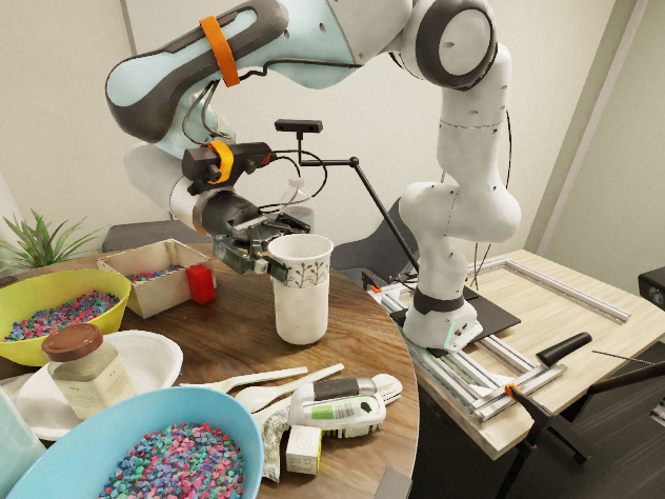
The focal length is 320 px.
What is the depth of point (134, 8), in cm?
126.6
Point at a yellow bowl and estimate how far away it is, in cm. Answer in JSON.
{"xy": [48, 290], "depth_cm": 47.9}
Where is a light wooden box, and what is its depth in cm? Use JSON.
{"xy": [143, 305], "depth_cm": 49.7}
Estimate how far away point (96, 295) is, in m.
0.491
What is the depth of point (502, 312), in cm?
96.2
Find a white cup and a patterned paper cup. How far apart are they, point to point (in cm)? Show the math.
White cup: pixel (299, 310), depth ≈ 43.7 cm
Patterned paper cup: pixel (310, 267), depth ≈ 40.8 cm
Difference in the image plane ≈ 6.0 cm
Depth difference = 43.7 - 40.8 = 2.9 cm
Straight-line distance = √(difference in the image plane² + depth difference²) = √(6.0² + 2.9²) = 6.7 cm
